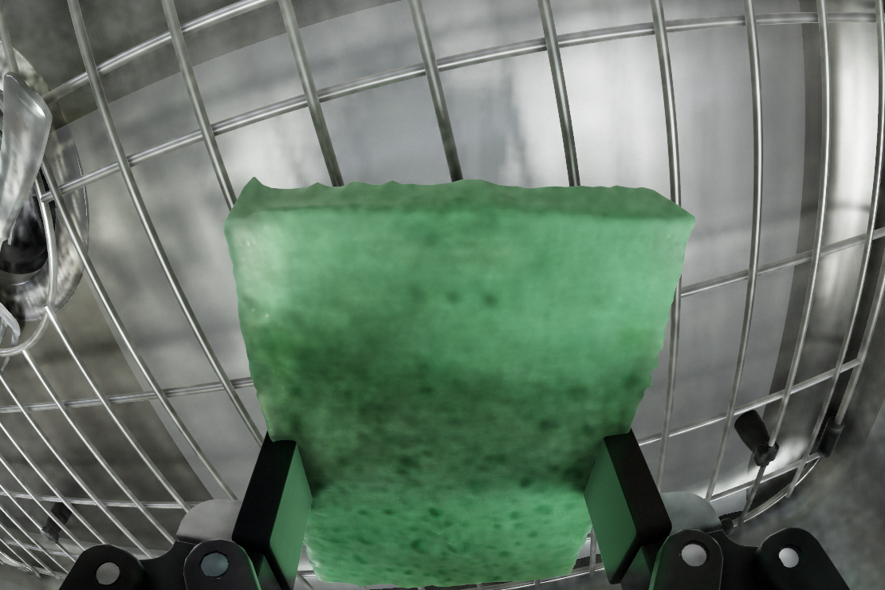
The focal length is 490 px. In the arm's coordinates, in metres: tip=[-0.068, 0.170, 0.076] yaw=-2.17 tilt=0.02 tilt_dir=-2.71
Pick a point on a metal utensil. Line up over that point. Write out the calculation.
Metal utensil: pixel (29, 131)
Where the gripper would land: (441, 314)
Offset right in the image ≈ -0.105 m
Offset up in the image ≈ 0.074 m
Image right, in the arm's axes = (cos(yaw), sin(yaw)) = (cos(-2.17), sin(-2.17)) = (-0.564, -0.826)
Image up, in the arm's axes = (-sin(yaw), cos(yaw)) = (0.826, -0.564)
Move = offset right × image right + offset up × image up = -0.105 × (-0.564, -0.826) + 0.074 × (0.826, -0.564) = (0.120, 0.045) m
Goal = tip + move = (-0.068, 0.170) + (0.120, 0.045) = (0.052, 0.215) m
Distance to move = √(0.120² + 0.045²) = 0.128 m
Lined up already (within 0.02 m)? 0.128 ≥ 0.02, so no
